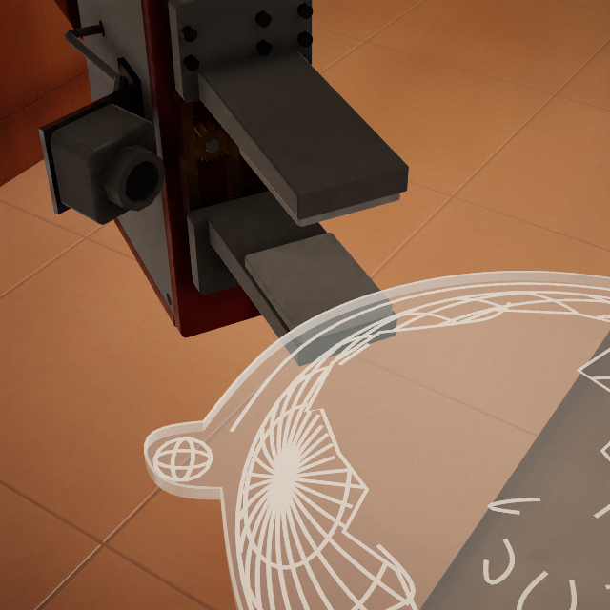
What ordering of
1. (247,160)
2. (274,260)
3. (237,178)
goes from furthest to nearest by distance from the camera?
(237,178)
(274,260)
(247,160)

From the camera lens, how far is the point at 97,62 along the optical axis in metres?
0.302

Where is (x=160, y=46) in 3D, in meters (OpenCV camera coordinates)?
(-0.039, -0.069, 0.275)

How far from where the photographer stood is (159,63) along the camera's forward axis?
10.94 inches

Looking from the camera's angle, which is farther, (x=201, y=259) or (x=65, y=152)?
(x=201, y=259)

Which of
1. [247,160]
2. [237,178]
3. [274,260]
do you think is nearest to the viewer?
[247,160]

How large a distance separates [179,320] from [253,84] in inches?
3.93

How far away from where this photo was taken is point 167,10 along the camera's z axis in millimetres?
267

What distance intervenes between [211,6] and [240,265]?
6.9cm

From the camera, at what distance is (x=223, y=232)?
29.3 cm

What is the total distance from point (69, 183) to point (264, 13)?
7.0 centimetres

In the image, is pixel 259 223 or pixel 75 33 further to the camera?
pixel 75 33

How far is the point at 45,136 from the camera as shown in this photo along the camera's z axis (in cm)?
27.4

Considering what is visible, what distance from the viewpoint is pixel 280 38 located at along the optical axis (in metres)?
0.273

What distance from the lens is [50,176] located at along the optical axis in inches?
11.11

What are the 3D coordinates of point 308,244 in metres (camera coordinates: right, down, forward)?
(0.001, -0.017, 0.283)

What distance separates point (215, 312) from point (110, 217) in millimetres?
67

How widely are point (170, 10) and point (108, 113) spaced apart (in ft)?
0.123

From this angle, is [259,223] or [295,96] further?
[259,223]

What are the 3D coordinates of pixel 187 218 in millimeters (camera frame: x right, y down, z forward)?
(-35, -25, 302)

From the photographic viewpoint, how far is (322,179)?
9.09 inches

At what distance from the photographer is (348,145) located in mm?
242

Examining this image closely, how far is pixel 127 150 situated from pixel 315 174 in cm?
6.6
